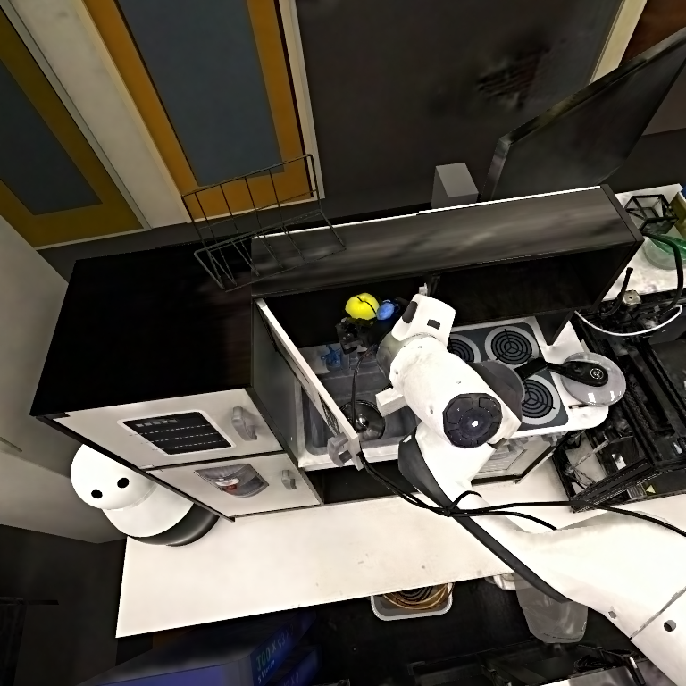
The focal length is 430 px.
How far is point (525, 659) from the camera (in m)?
1.690
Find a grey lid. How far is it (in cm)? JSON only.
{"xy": [581, 377], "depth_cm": 90.7}
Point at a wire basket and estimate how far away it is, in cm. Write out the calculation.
Location: (314, 175)
Endpoints: (242, 175), (271, 256)
Apparent span = √((271 - 242)² + (256 - 175)²) = 86 px
Real span ≈ 12.3 cm
Distance = focal length × real span / apparent span = 430 × 12.3 / 86 = 61.5 cm
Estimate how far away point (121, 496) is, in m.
0.962
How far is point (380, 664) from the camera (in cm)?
182.4
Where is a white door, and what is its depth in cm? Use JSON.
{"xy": [167, 422], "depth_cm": 65.2}
